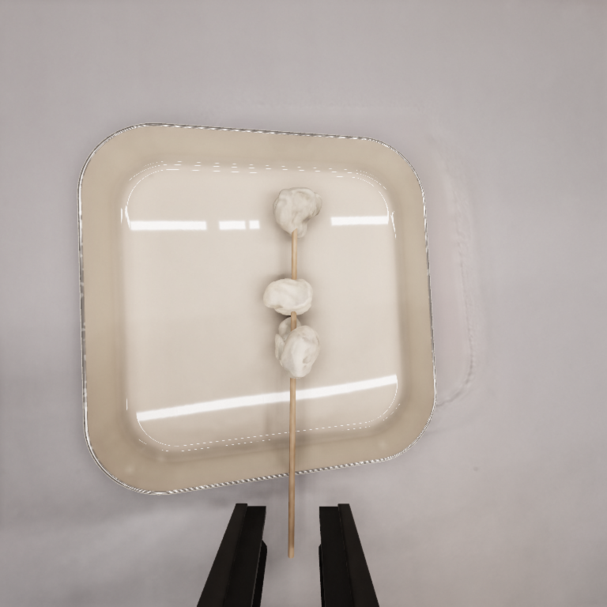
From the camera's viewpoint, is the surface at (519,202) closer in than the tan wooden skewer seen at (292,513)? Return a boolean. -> false
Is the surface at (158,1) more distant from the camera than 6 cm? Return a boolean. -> true
